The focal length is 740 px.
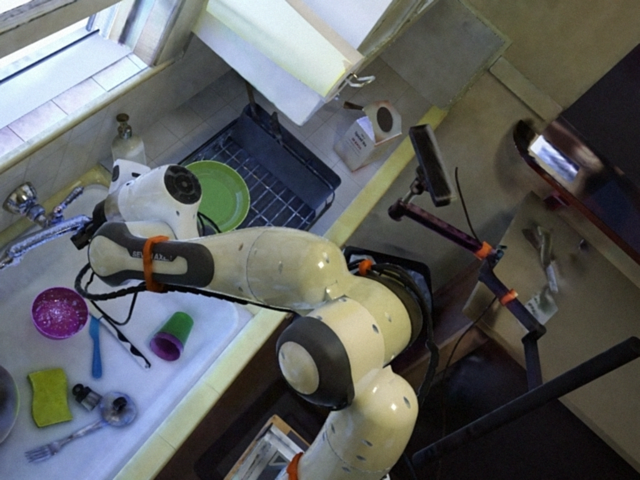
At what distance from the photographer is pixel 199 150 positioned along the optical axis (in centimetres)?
172.1

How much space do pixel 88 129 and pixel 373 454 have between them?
3.033 feet

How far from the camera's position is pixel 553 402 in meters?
2.160

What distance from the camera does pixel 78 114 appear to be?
1422 mm

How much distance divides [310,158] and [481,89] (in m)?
0.792

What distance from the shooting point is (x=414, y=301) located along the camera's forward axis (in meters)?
0.978

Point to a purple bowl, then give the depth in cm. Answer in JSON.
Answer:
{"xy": [51, 305], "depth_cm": 162.7}

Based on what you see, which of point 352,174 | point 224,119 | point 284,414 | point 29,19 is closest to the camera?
point 29,19

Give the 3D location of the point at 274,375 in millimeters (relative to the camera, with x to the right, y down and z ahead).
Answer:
(-170, 501, 2728)

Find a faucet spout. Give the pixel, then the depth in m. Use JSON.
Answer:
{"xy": [16, 250], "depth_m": 1.336}

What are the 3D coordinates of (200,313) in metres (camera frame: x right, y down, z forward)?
(-0.290, 0.178, 1.783)

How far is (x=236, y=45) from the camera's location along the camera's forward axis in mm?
1550

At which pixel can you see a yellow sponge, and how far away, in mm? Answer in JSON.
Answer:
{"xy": [51, 391], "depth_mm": 1560}

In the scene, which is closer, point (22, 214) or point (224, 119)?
point (22, 214)

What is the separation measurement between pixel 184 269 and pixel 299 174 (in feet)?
2.820

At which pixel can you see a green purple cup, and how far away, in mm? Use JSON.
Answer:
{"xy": [163, 349], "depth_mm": 1747}

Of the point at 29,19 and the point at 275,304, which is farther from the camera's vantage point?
the point at 29,19

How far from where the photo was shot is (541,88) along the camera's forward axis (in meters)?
2.269

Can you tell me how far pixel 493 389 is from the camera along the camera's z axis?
225.0cm

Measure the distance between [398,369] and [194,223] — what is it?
1475mm

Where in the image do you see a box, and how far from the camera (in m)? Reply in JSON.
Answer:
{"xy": [386, 122], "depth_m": 2.069}

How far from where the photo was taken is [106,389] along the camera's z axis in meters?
1.640
